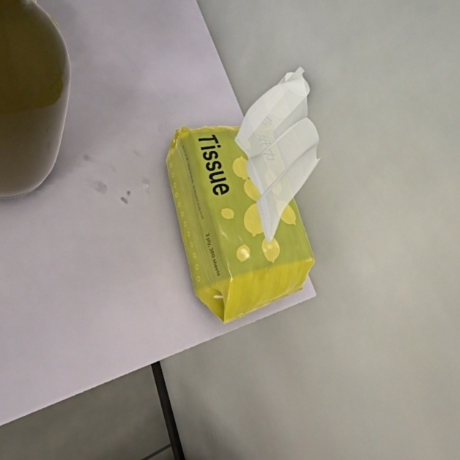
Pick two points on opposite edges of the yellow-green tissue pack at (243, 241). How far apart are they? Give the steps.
True size: about 17.9 cm
Endpoints: (206, 126), (264, 306)
Apparent size = sqrt((264 - 206)^2 + (306 - 126)^2) = 189 px
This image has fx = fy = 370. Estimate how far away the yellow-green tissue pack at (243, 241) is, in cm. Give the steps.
Depth = focal length * true size / apparent size = 370 * 17.9 / 189 = 35.0 cm
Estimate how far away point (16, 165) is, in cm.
26.5
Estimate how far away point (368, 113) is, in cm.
35.0
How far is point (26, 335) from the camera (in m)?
0.282
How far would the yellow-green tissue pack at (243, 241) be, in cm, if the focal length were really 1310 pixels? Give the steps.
Depth = focal length * true size / apparent size = 1310 * 17.9 / 189 = 124.1 cm
